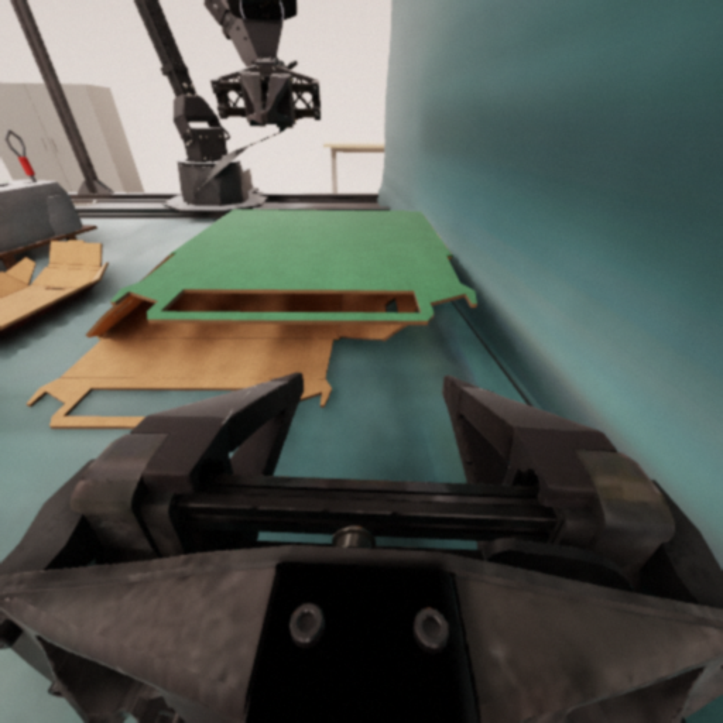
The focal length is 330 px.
the gable box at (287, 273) relative to gripper - 0.059 meters to the left; 0.029 meters up; 0.090 meters forward.
fingers to the tray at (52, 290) forward along the tool axis - 0.232 meters.
gripper approach offset of the spot at (19, 305) - 0.191 meters.
